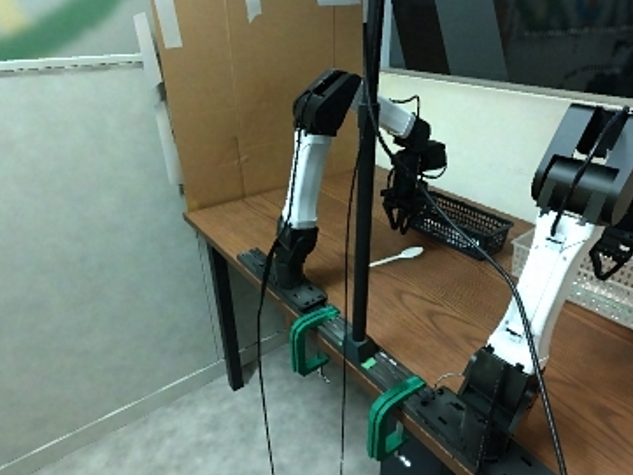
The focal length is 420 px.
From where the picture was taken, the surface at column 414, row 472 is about 105cm away.
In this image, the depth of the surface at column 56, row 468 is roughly 142cm.
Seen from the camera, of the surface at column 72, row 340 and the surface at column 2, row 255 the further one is the surface at column 72, row 340.
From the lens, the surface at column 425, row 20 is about 139cm away.
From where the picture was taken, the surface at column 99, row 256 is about 127cm away.
